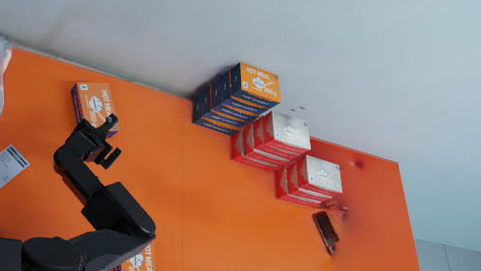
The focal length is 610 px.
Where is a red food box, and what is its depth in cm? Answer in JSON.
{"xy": [273, 135], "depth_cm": 212.9}
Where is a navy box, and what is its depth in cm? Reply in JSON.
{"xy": [198, 117], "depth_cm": 222.4}
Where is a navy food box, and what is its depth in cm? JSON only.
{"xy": [225, 78], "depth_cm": 214.3}
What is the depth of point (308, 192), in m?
2.29
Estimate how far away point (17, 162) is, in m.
1.76
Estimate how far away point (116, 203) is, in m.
1.50
